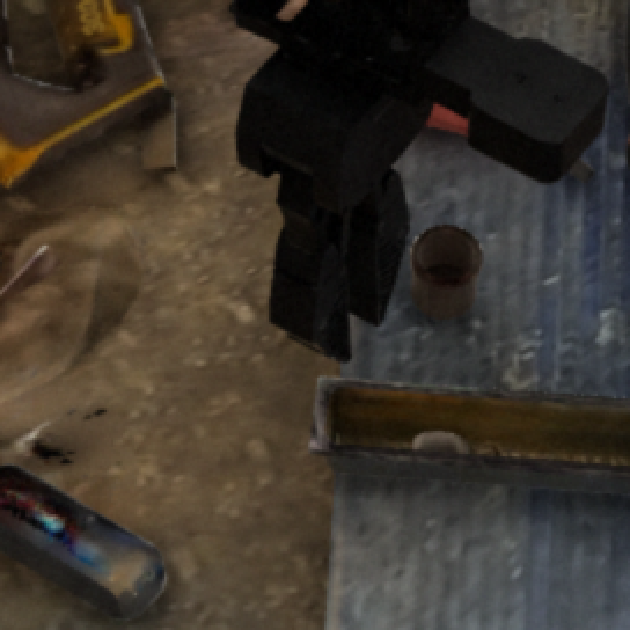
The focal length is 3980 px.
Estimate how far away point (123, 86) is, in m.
2.09
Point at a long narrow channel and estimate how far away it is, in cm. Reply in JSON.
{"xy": [513, 457], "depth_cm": 188.9}
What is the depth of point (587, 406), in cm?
190.6
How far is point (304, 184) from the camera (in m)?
1.77
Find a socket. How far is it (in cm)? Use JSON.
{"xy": [441, 297], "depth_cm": 195.1}
